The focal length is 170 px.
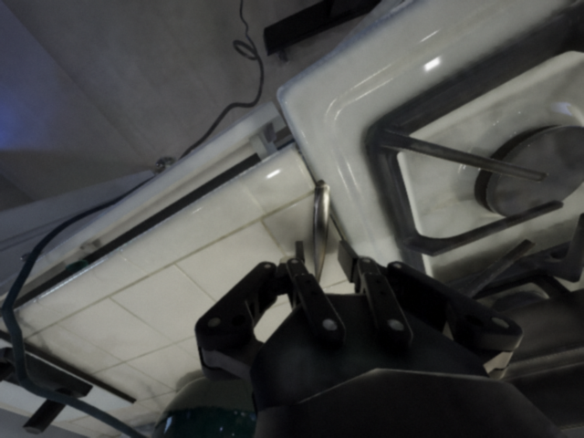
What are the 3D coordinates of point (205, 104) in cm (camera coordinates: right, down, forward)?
(-44.5, -59.1, 89.6)

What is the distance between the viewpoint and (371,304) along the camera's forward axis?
80mm

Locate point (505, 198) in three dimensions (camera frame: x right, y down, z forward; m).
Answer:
(0.200, -0.019, 0.163)

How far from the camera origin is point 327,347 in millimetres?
63

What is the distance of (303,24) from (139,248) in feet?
3.049

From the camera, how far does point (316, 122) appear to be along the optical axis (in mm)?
127

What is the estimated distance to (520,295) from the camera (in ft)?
0.800

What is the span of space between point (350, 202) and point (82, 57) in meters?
1.439

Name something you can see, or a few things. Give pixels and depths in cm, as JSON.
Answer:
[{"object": "fork", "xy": [318, 226], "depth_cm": 15.9}, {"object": "burner grate", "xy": [394, 126], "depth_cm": 12.3}, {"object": "power cord", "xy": [221, 118], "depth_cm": 37.8}]

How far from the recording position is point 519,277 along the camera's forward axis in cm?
19.5

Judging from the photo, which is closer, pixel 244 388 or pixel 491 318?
pixel 491 318

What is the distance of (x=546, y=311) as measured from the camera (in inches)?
6.66

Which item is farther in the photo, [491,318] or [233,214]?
[233,214]

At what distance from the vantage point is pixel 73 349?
0.262 m

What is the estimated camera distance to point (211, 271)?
192mm

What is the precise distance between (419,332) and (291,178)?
0.397ft

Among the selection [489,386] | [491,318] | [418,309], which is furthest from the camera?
[418,309]

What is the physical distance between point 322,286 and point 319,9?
955mm
